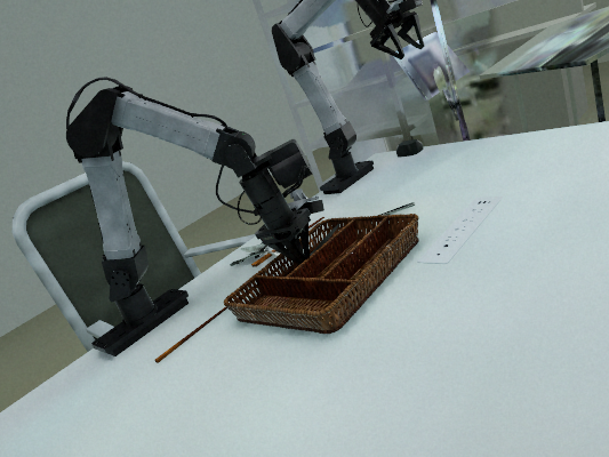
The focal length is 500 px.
**Question:** Estimate the distance between the camera and the brown wicker cutlery tray near <322, 307>.
**Answer:** 83.1 centimeters.

**Question:** For this image, determine the depth of pixel <109, 105>.
**Answer:** 82.1 centimeters.

**Question:** In three-dimensional space, how far apart are the brown wicker cutlery tray near <322, 307> and pixel <147, 193>?
**Answer:** 103.7 centimeters.

**Question:** Find the distance between pixel <521, 245> and pixel <162, 310>.
**Answer:** 68.3 centimeters.

**Question:** Depth estimate for pixel <521, 245>, please.
**Answer:** 80.9 centimeters.

**Question:** If you measured straight from pixel <171, 298> to pixel <523, 408> with a ruler, what would you get?
**Answer:** 73.2 centimeters.

